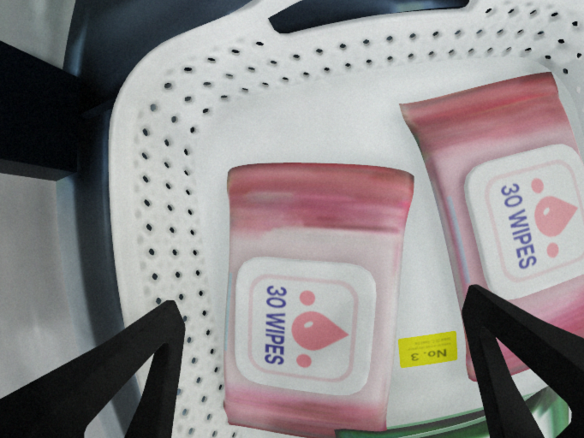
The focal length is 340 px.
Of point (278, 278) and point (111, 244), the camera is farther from point (111, 244).
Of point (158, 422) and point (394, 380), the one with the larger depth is point (394, 380).
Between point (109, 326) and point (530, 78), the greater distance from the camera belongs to point (109, 326).
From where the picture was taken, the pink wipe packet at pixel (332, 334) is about 0.15 meters away.
